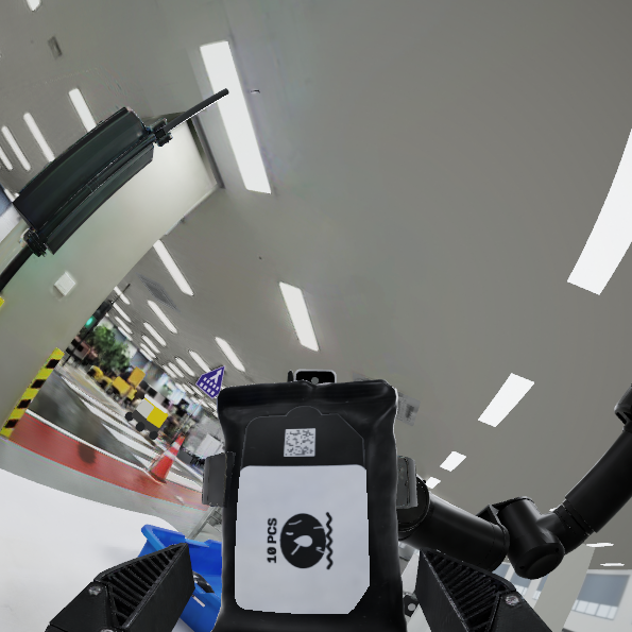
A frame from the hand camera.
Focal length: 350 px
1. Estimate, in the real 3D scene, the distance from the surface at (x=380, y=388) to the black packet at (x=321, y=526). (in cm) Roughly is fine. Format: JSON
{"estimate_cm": 7}
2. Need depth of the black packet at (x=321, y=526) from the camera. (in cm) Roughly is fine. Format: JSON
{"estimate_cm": 12}
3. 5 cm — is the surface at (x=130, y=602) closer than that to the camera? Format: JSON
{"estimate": false}
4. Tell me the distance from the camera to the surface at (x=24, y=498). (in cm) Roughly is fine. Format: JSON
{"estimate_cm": 33}
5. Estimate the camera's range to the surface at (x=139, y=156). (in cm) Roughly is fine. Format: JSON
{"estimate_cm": 145}
